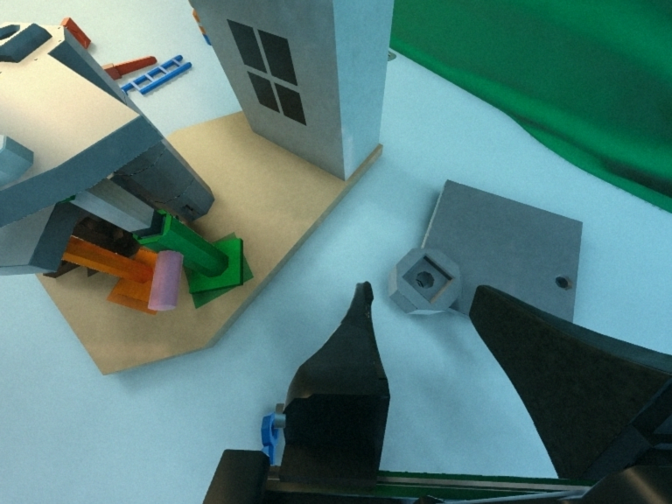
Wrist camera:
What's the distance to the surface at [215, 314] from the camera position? About 6.2 in.
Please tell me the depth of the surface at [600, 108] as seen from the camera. About 7.2 in.
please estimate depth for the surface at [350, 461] About 2.1 in.
